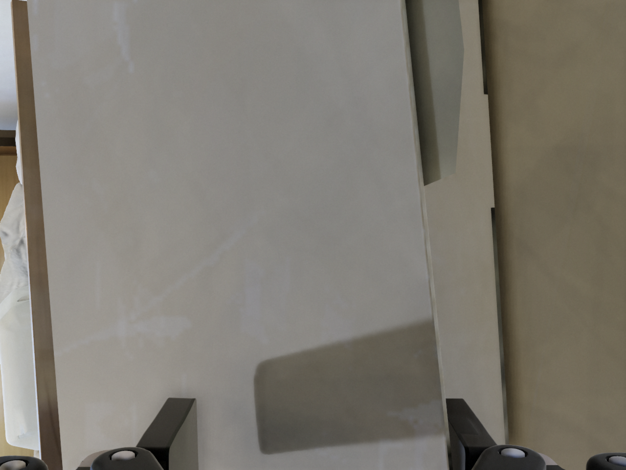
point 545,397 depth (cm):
30.5
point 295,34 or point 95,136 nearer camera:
point 295,34
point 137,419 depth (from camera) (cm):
19.8
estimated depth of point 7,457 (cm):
12.5
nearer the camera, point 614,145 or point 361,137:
point 361,137
